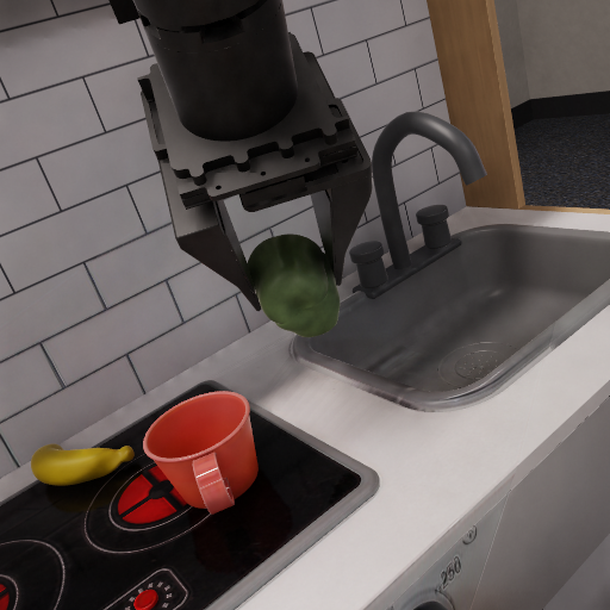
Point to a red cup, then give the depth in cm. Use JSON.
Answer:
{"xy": [217, 475], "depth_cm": 29.3}

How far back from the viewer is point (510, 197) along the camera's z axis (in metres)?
0.60

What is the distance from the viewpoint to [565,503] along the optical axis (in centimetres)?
33.1

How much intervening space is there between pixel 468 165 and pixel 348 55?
0.582ft

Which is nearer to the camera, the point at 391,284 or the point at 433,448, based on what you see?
the point at 433,448

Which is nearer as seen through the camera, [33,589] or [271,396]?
[33,589]

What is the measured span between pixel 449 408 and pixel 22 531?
0.25m

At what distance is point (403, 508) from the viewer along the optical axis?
29.5 cm

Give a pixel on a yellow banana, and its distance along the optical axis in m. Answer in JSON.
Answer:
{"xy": [80, 467], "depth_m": 0.374}

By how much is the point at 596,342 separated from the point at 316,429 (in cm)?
17.3

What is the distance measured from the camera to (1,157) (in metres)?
0.40

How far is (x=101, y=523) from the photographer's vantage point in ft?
1.13

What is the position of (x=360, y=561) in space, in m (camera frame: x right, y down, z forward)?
(0.024, 0.112, 0.274)

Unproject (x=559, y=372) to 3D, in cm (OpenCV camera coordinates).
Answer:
(14.3, 3.8, 35.4)

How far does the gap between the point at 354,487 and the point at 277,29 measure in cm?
21.2

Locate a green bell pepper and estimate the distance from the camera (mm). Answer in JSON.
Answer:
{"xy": [305, 272], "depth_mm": 317}

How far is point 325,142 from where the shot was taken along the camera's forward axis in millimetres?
274

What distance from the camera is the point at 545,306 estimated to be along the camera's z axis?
21.15 inches

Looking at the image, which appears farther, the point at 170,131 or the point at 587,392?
the point at 587,392

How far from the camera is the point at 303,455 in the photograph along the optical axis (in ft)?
1.14
